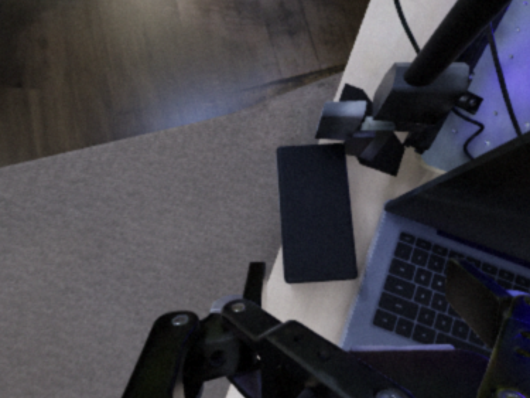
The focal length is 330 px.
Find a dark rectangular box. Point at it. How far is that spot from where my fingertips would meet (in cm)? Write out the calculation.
Where the fingertips would meet: pixel (350, 265), depth ≈ 16.9 cm
Dark rectangular box: pixel (321, 204), depth ≈ 33.8 cm
Forward = object depth − fingertip depth = 33.8 − 16.9 = 16.9 cm
Right of the fingertips ≈ 0.5 cm
Down from the fingertips ≈ -3.0 cm
Distance = √(forward² + right² + down²) = √(16.9² + 0.5² + (-3.0)²) = 17.2 cm
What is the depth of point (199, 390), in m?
0.10
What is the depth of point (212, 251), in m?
1.10
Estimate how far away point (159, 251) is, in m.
1.10
